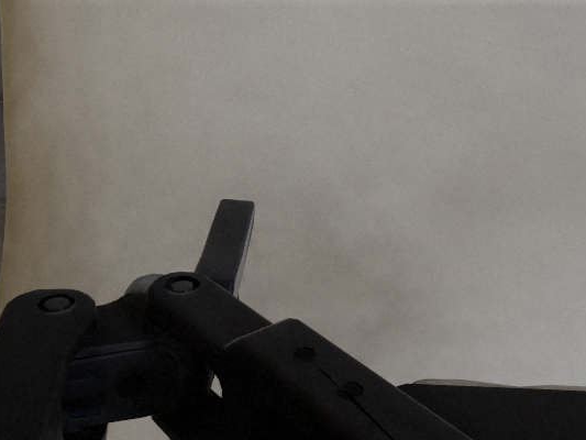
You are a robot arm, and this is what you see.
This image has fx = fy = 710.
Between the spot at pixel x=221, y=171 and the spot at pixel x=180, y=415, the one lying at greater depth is the spot at pixel x=221, y=171.
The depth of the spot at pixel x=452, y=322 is 21 centimeters.
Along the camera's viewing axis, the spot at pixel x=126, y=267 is 22 centimeters out.
